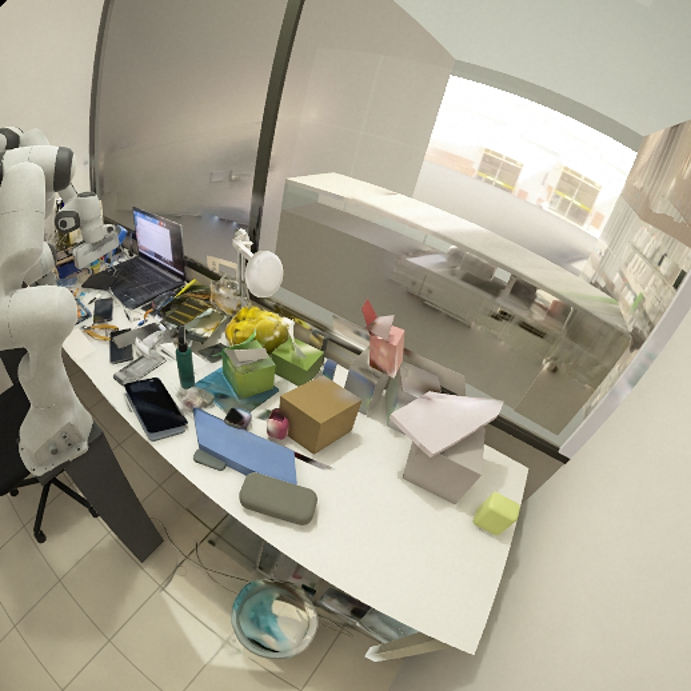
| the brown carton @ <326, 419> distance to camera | 75cm. |
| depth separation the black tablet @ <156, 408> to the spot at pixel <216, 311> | 32cm. |
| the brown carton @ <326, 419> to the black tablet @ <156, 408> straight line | 43cm. |
